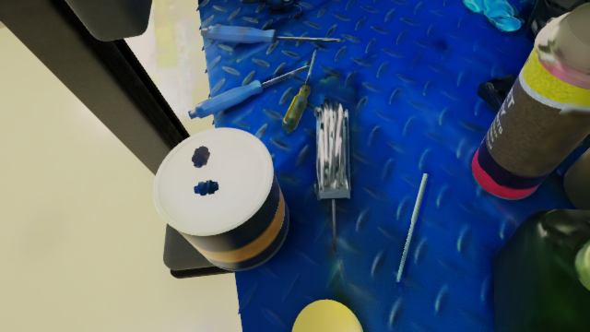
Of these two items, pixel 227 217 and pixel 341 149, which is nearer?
pixel 227 217

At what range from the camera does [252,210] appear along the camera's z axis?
28.9 centimetres

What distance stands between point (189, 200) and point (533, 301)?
0.26 meters

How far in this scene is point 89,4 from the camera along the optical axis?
0.53 meters

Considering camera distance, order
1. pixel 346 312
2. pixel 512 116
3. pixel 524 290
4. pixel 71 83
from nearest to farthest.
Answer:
pixel 524 290, pixel 512 116, pixel 346 312, pixel 71 83

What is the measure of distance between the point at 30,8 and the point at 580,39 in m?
0.69

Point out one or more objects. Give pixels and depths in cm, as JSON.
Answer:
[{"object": "blue screwdriver", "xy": [218, 34], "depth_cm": 51.9}, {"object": "yellow screwdriver", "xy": [293, 109], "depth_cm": 43.3}]

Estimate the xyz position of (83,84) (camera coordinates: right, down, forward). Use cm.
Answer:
(-40.7, -15.7, 71.4)

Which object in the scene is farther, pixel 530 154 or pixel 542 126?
pixel 530 154

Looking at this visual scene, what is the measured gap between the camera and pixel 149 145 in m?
0.91

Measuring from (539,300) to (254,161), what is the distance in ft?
0.74

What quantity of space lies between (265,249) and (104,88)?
1.839 ft

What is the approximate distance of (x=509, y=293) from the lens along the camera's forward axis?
0.957ft

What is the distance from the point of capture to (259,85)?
464 millimetres

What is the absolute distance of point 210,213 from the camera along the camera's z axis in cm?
29.4

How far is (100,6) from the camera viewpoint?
0.54 meters

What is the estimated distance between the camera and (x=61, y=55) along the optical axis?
65.1 cm

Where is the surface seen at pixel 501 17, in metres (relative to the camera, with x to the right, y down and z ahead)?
(0.261, -0.186, 0.467)
